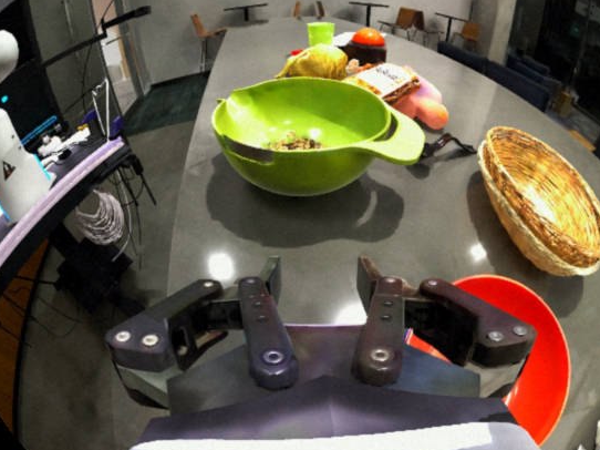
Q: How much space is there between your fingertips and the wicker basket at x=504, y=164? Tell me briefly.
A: Around 331 millimeters, I'd say.
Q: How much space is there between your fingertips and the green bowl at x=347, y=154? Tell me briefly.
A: Around 99 millimeters, I'd say.
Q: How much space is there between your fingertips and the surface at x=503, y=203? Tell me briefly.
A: Around 196 millimeters, I'd say.
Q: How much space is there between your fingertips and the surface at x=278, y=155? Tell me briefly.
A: Around 96 millimeters, I'd say.
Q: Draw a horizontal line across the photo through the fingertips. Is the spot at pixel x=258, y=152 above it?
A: Yes.
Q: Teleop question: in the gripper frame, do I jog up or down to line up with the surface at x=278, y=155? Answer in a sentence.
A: Go up.
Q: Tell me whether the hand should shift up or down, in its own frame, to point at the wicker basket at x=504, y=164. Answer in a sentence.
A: Shift up.
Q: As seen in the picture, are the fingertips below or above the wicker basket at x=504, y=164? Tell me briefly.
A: The fingertips appear below the wicker basket at x=504, y=164 in the picture.
